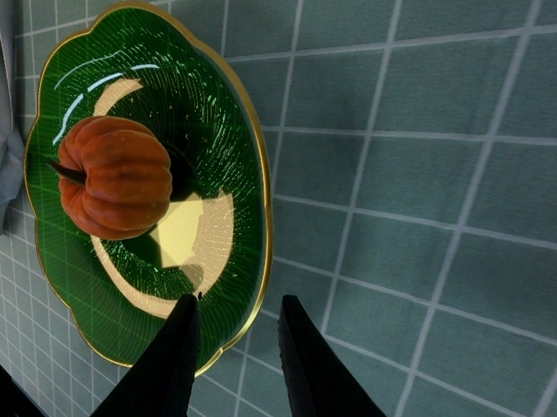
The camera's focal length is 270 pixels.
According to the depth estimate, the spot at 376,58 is 14 centimeters from the camera.
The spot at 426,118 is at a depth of 14 centimeters.
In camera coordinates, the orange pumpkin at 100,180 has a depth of 14 centimeters.
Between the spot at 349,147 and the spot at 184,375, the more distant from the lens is the spot at 349,147.
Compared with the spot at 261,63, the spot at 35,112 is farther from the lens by 10 centimeters.
